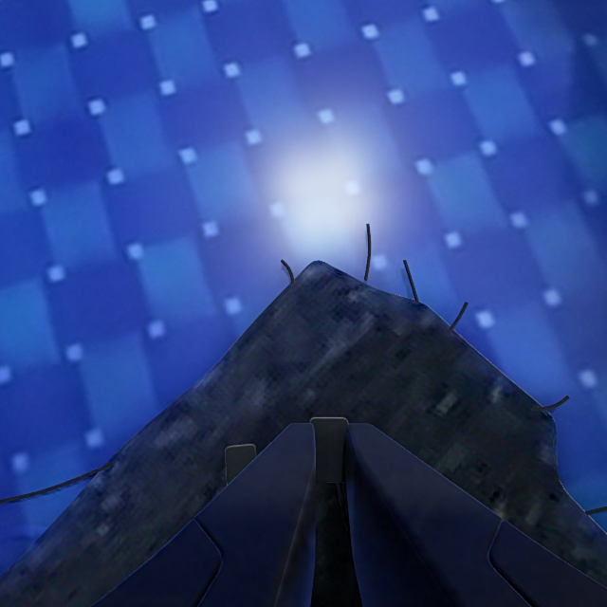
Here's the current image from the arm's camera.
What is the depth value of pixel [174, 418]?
12.4 cm from the camera.
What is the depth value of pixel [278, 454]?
6.5 cm from the camera.
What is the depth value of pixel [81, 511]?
12.2 cm from the camera.
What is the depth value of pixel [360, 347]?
12.3 cm from the camera.
